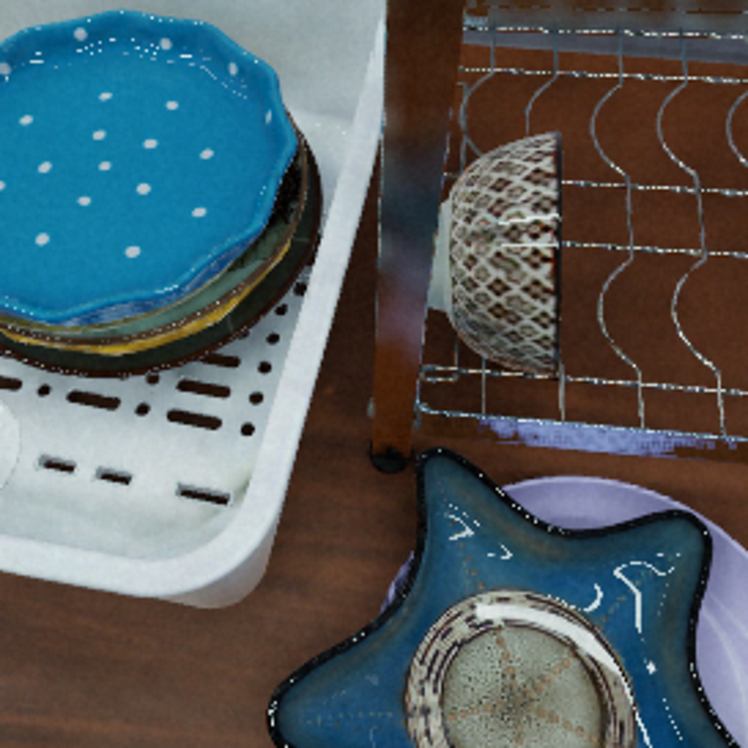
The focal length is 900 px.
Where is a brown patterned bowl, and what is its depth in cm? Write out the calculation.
Pixel: (516, 269)
Edges: (494, 150), (494, 361)
Apparent span = 361 − 150 = 211 px
True span ≈ 9.7 cm
Distance = focal length × true span / apparent span = 900 × 9.7 / 211 = 41.4 cm
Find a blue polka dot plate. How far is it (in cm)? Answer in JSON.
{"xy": [61, 190], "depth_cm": 44.2}
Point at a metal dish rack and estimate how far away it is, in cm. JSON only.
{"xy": [415, 171], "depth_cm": 27.1}
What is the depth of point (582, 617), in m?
0.42
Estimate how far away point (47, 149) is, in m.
0.46
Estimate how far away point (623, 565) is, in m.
0.43
